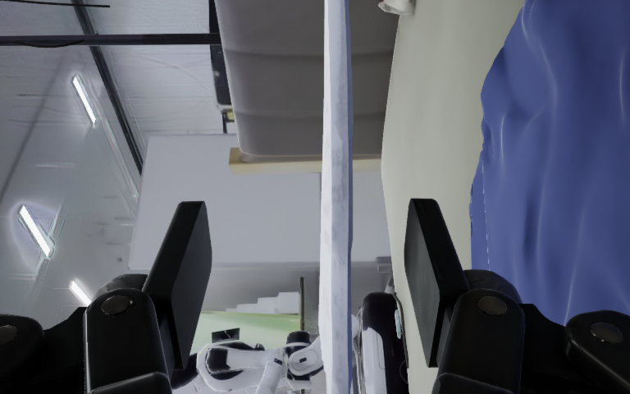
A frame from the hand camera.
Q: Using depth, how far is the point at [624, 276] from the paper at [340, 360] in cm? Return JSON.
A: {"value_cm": 20.5}
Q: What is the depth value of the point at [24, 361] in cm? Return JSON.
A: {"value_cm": 8.9}
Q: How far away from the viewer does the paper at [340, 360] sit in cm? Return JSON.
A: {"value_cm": 14.1}
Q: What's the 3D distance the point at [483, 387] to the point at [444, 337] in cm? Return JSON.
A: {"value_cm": 2.9}
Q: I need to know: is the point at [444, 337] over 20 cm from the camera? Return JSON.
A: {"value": false}
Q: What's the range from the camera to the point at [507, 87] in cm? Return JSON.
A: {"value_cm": 45.2}
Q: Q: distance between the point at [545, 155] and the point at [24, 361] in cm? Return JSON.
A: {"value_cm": 35.3}
